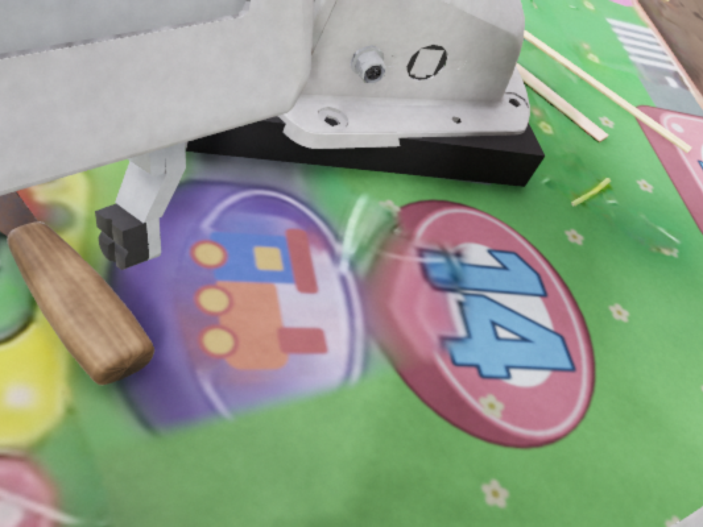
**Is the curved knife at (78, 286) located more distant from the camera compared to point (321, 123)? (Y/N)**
N.

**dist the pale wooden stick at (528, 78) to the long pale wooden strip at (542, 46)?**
5.7 cm.

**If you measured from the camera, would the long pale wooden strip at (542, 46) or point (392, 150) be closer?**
Point (392, 150).

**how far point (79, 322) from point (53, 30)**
12.0 cm.

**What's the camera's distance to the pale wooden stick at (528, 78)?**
54.9 cm.

